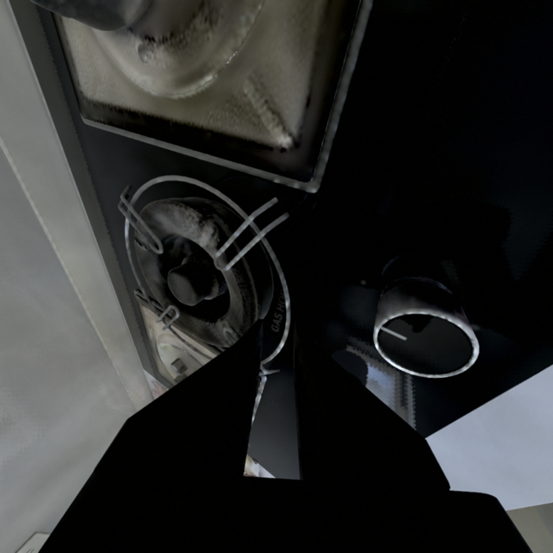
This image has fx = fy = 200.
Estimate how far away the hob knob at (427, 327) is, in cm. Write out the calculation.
Actual size: about 4.3 cm
Endpoints: (421, 376), (433, 284)
Apparent size = sqrt((433 - 421)^2 + (376 - 284)^2) = 93 px
Distance = focal length * actual size / apparent size = 200 * 4.3 / 93 = 9.2 cm
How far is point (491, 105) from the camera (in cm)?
7.0
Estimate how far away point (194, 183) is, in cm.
10.6
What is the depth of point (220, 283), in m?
0.158
